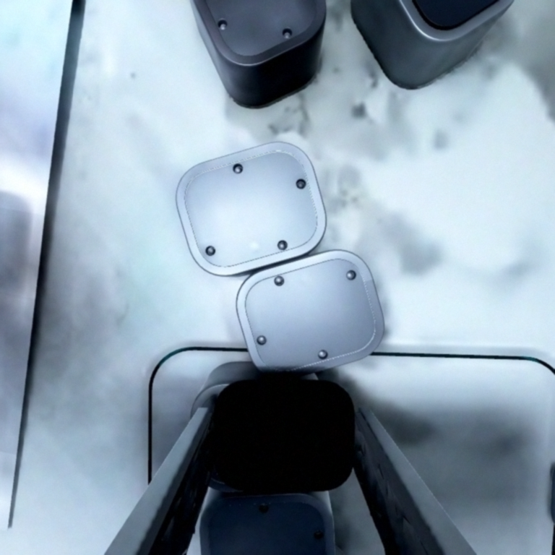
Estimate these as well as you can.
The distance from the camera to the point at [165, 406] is 11 cm.
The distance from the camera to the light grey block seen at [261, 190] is 8 cm.
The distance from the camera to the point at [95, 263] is 11 cm.
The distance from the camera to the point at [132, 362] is 11 cm.
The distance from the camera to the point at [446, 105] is 10 cm.
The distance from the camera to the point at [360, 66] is 10 cm.
